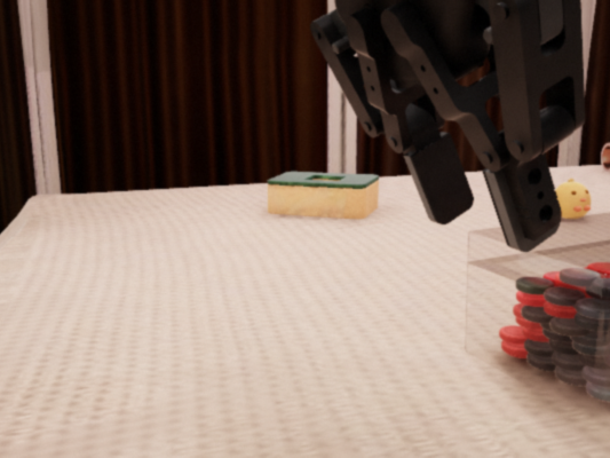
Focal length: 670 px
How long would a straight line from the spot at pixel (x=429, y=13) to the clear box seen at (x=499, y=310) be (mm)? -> They're about 158 mm apart.
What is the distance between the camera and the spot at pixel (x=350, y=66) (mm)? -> 301 mm from the camera.
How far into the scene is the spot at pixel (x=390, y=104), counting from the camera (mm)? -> Around 277 mm.
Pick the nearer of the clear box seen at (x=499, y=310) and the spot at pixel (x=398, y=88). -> The spot at pixel (x=398, y=88) is closer to the camera.
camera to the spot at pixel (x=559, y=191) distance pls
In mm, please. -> The camera is 644 mm from the spot at pixel (x=559, y=191).
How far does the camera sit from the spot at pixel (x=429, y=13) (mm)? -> Maybe 226 mm.
